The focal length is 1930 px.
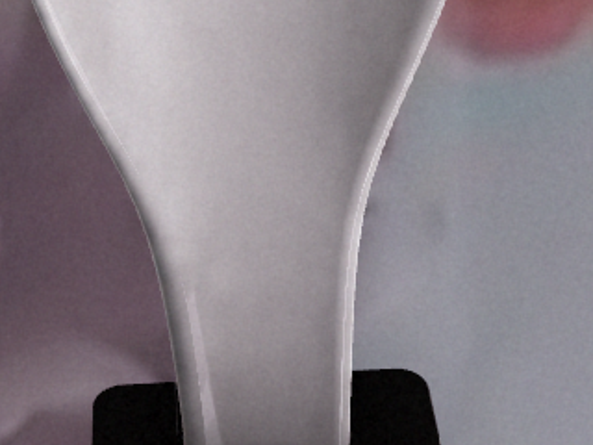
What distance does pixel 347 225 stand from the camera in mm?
152

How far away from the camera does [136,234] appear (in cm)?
20.6

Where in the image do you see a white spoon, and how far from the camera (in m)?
(238, 88), 0.150 m

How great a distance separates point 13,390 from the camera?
0.21m

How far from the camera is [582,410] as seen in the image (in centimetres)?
21.6

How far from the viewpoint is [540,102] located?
0.20 meters
